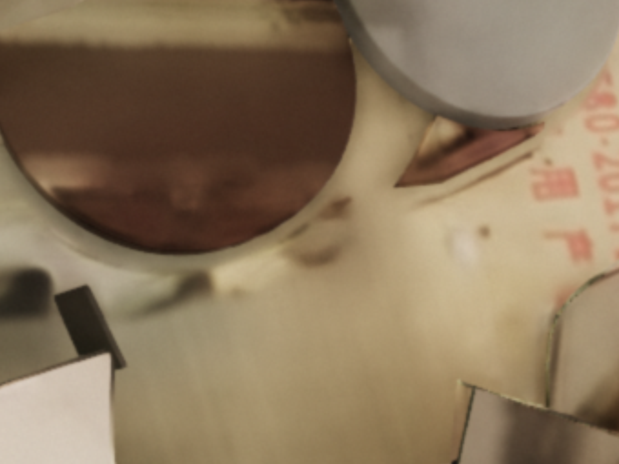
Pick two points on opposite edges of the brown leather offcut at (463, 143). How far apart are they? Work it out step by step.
True span ≈ 3.0 cm
Opposite edges: (451, 120), (475, 167)
Span in the image = √((475 − 451)² + (167 − 120)²) = 53 px
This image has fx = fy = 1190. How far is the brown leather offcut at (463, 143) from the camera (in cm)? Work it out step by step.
Distance = focal length × true span ÷ span in the image = 1190 × 3.0 ÷ 53 = 67.4 cm
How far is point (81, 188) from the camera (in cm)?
60.0
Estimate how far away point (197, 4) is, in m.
0.642
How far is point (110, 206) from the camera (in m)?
0.603
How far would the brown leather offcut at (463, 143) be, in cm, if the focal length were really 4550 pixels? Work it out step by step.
Distance = focal length × true span ÷ span in the image = 4550 × 3.0 ÷ 53 = 257.5 cm
